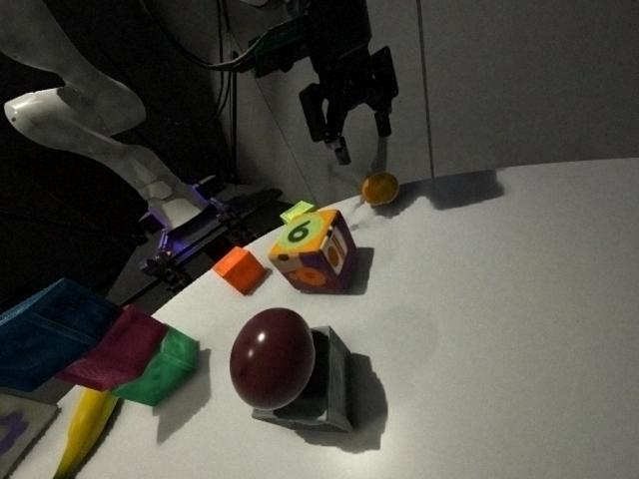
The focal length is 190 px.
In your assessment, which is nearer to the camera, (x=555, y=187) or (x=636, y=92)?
(x=555, y=187)

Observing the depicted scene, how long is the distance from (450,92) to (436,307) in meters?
0.86

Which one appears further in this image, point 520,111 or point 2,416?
point 520,111

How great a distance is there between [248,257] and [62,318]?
0.595 ft

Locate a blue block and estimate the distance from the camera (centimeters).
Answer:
[61, 335], 14.9 centimeters

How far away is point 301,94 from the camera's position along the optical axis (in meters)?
0.22

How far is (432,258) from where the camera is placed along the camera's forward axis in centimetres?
21.3

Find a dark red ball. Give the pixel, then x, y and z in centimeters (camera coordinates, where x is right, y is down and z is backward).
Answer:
(284, 357), at (-1.9, 6.2, -9.8)

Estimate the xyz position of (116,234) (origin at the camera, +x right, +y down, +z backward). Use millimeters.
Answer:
(-885, -24, -814)

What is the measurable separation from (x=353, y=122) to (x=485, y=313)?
114.9cm

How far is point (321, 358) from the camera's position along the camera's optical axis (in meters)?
0.13

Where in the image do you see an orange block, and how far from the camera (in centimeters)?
(232, 266), 28.4 centimeters

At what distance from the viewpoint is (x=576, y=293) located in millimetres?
141

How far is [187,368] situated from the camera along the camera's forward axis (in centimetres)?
22.9

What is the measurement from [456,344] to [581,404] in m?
0.06

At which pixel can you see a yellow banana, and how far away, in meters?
(99,411), 0.222 meters

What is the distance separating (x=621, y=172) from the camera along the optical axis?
197 mm

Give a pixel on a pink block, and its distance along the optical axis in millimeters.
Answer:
[127,360], 186 millimeters

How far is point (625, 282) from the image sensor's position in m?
0.13

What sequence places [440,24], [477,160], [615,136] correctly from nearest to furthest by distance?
[615,136] → [440,24] → [477,160]

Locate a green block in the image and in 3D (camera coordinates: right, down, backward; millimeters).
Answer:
(182, 357), at (-172, 148, -234)

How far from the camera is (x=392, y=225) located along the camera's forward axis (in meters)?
0.28

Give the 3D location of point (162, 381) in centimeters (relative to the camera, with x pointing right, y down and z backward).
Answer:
(-18.5, 16.7, -21.9)
